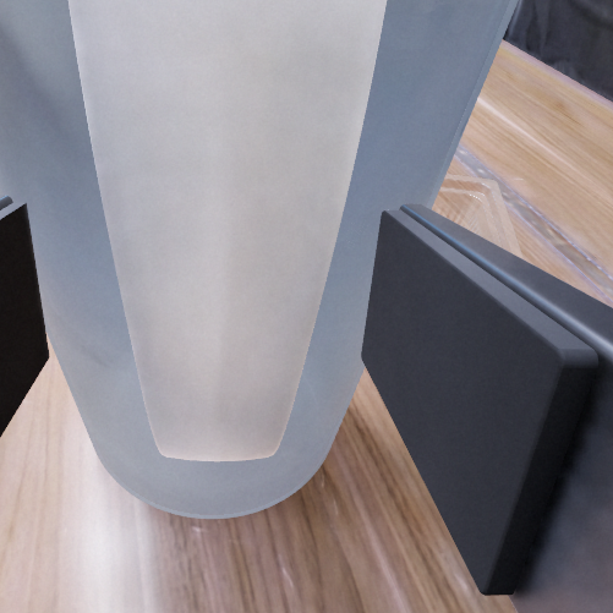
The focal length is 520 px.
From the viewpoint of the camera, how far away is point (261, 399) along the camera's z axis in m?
0.09

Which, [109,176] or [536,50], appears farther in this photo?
[536,50]

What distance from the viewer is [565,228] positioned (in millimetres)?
477

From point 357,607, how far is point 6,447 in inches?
7.41

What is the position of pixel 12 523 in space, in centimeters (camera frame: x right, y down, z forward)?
(-13.7, 10.1, 22.4)

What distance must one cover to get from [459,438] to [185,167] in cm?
4.3

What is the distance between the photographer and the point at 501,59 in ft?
2.62

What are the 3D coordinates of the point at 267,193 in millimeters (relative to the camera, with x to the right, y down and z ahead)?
(-5, -13, 61)

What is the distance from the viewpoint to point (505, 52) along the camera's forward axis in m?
0.83

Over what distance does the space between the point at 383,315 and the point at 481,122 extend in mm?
602

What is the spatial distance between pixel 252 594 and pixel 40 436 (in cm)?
13.6

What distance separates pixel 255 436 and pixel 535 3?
2.956 feet

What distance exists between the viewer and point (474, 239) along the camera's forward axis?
7.1 cm

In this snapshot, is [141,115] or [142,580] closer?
[141,115]

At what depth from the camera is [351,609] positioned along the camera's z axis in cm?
22.2

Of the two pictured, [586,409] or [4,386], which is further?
[4,386]

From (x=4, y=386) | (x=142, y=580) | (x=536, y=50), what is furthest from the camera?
(x=536, y=50)

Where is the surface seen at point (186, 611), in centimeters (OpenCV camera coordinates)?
(-5.1, 12.9, 21.0)

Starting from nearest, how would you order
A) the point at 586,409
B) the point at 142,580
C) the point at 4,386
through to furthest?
the point at 586,409 → the point at 4,386 → the point at 142,580

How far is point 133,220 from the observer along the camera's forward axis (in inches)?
2.43

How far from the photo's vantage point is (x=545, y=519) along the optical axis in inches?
1.96

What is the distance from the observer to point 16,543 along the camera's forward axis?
21.8 centimetres
